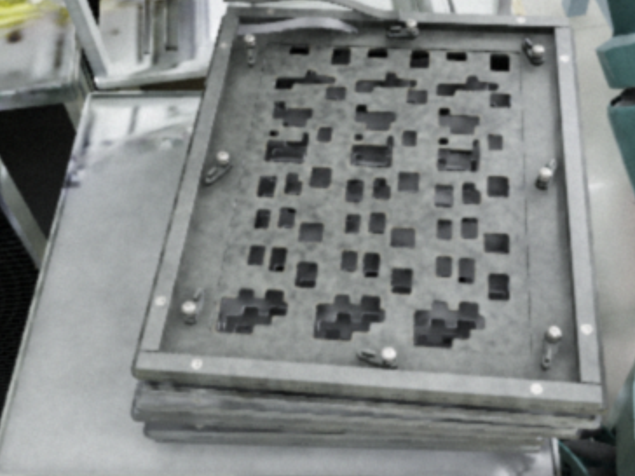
Determine the physical width of the dark grey carrier tray located at (x=539, y=347). Report lengths in mm. Digits only.
237
Estimate the camera's range to the dark grey carrier tray located at (x=539, y=347). Report lengths in mm. Digits only.
459
What is the depth value of the grey fixture located at (x=372, y=421), in mm? Digits only.
476
